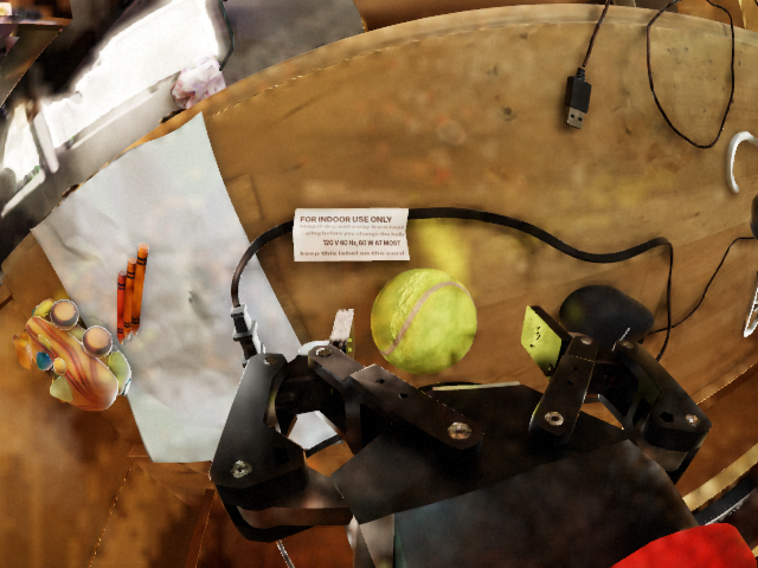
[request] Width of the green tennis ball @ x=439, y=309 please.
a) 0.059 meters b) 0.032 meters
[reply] a
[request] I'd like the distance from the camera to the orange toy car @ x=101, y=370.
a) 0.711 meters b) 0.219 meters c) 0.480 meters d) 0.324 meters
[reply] b
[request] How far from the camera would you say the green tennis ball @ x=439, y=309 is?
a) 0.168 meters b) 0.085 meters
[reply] a
